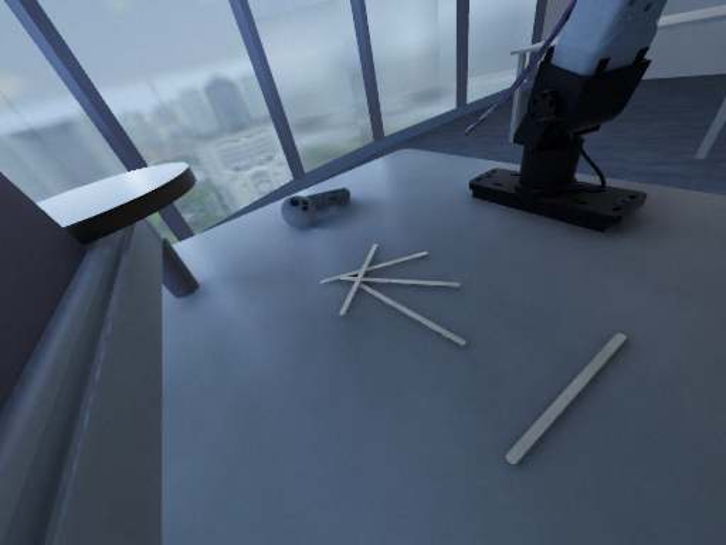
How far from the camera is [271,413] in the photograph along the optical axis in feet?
0.729

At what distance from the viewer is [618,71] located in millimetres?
248

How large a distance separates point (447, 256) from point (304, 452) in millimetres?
251

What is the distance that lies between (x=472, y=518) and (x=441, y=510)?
0.017 metres

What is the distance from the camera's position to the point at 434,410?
0.198 m

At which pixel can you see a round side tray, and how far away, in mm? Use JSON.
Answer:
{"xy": [87, 215], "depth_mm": 202}

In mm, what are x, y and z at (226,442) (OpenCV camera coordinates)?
(-106, 132, 212)

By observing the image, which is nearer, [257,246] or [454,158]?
[257,246]

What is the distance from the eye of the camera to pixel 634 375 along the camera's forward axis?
0.190m

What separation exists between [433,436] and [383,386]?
0.051 metres

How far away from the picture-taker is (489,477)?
0.534 ft

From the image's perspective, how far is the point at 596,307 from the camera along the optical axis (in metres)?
0.238

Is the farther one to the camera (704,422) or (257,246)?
(257,246)

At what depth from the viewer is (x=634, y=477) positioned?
5.91 inches

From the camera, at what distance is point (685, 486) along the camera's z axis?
14.4 centimetres

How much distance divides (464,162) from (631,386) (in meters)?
0.491

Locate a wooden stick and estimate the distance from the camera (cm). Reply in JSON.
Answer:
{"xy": [539, 427], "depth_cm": 17.5}

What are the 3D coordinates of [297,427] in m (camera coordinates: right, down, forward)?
(-0.051, 0.119, 0.209)

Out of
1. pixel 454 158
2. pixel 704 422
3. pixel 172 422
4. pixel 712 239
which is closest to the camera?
pixel 704 422
